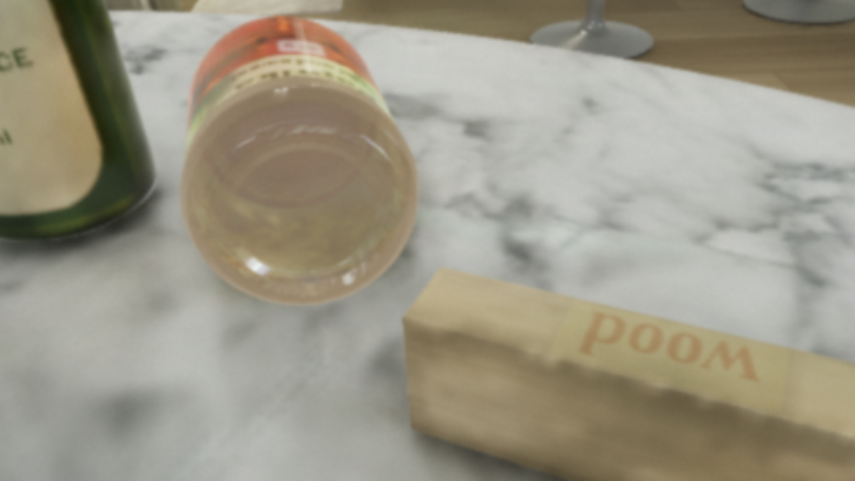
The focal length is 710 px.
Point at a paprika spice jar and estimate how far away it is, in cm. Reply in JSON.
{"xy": [265, 151], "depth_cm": 12.3}
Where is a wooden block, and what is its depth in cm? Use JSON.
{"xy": [827, 434], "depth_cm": 8.7}
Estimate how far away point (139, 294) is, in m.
0.157
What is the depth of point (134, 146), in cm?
17.5
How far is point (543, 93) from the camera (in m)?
0.230
